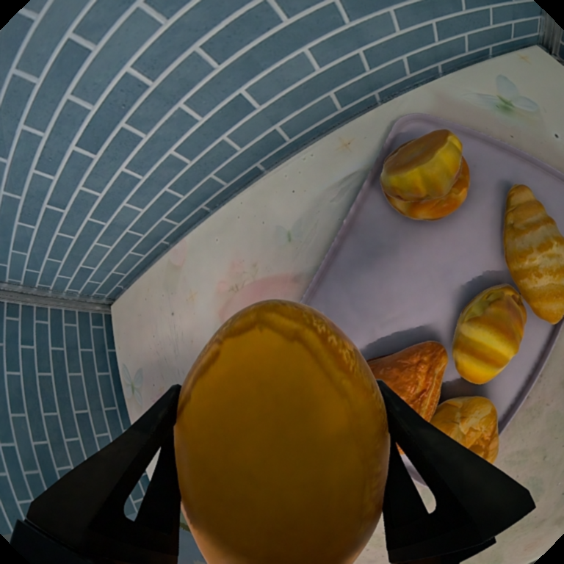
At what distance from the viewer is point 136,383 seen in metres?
0.474

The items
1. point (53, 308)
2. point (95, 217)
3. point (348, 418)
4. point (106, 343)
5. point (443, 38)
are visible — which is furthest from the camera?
point (106, 343)

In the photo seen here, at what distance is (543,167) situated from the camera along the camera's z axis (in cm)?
16.7

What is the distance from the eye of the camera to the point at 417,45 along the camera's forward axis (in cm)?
21.3

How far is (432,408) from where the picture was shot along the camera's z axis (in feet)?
0.629

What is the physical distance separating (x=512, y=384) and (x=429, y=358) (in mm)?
107

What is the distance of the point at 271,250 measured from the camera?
34.4 cm

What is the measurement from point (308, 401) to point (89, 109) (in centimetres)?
34.1

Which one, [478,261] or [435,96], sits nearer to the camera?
[478,261]

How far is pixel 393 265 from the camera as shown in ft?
0.848

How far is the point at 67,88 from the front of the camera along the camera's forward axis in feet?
0.496

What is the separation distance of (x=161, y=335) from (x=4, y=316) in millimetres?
415

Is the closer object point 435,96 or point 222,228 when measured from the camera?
point 435,96

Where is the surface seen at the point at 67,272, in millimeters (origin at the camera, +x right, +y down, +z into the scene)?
(-465, -22, 432)

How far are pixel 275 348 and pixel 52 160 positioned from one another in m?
0.373

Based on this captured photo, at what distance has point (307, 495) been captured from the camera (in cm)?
5.5

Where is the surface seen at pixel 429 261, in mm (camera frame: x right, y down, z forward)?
(153, -22, 239)
